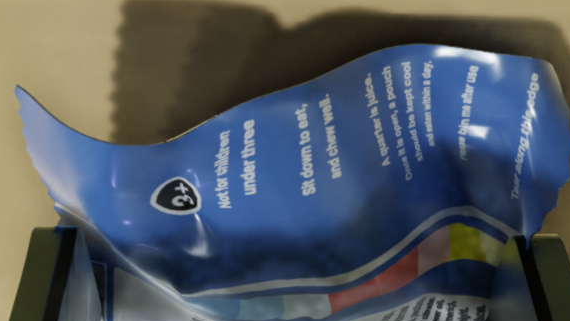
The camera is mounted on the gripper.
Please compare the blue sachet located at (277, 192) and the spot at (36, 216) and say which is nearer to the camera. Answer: the blue sachet located at (277, 192)
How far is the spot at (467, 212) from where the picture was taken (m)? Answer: approx. 0.123 meters
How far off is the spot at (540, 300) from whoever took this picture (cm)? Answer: approx. 10.7 centimeters
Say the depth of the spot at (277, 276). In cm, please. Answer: approx. 11.2 centimeters
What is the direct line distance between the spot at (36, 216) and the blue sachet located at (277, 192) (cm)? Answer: approx. 5.3 centimeters
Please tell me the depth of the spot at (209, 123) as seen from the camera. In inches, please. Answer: approx. 3.8 inches
